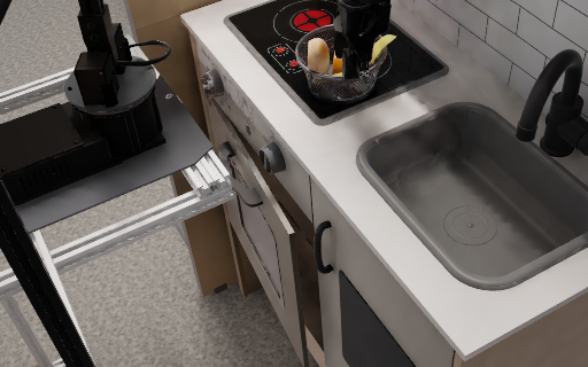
The control knob at (213,85) has a depth from the camera of 1032 mm.
The oven door at (257,210) has a depth from the camera of 1053 mm.
The spot at (312,156) has a depth from the camera of 840 mm.
The beige elongated block at (320,64) has a depth from the camera of 849 mm.
The grey mesh basket at (362,90) has a depth from the camera of 907 mm.
The spot at (343,194) has a depth from the camera of 796 mm.
